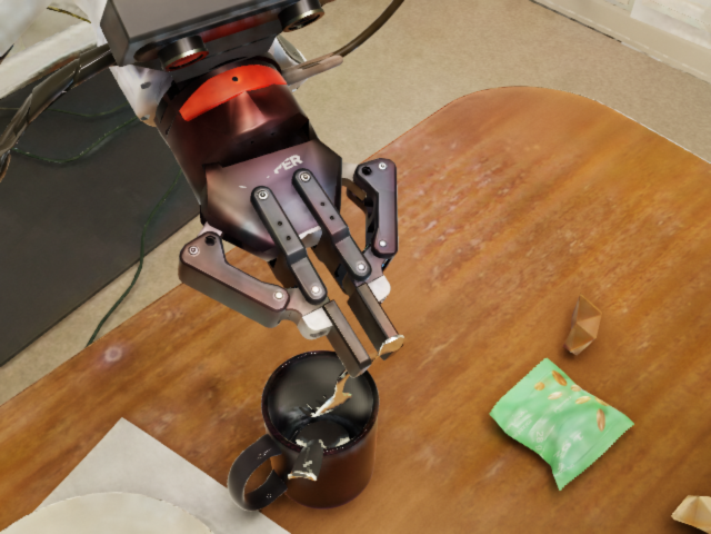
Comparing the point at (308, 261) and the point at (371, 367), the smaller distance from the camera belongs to the point at (308, 261).
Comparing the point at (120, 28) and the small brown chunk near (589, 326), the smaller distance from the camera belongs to the point at (120, 28).
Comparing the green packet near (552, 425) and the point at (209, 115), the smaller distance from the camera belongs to the point at (209, 115).
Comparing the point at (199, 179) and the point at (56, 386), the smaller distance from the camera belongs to the point at (199, 179).
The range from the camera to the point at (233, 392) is 0.665m.
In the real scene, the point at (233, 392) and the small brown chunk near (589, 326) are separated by 0.308m, point to point.
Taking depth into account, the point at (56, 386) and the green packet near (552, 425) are 0.412m apart.
